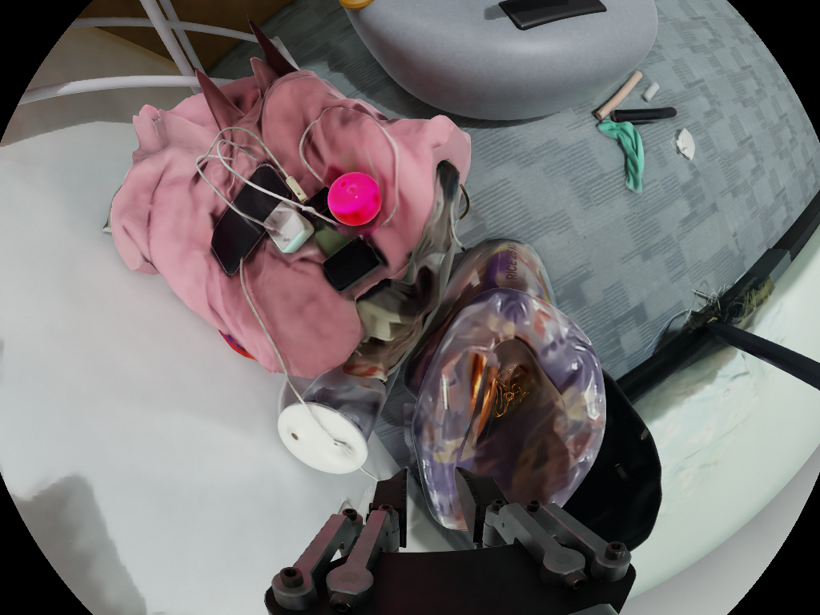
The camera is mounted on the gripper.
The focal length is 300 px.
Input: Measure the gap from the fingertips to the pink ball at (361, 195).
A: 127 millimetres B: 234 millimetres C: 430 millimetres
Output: B
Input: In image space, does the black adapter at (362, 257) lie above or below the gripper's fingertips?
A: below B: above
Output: B
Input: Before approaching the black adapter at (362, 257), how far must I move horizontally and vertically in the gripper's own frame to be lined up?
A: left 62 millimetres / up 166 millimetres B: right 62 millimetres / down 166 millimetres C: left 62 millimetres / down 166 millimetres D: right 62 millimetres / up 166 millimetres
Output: A
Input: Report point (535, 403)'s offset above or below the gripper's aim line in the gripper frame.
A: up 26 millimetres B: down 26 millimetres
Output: B
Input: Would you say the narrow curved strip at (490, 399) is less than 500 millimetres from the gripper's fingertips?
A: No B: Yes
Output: B
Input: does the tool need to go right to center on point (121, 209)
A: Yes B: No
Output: B
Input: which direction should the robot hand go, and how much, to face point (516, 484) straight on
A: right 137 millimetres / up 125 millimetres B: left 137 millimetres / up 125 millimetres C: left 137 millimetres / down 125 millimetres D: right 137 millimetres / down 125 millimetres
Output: D
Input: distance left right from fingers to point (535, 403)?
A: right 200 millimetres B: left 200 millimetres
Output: A
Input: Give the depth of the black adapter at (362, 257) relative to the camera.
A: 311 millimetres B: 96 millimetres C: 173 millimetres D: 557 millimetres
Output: A
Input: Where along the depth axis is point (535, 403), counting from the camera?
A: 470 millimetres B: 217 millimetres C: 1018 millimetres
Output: A
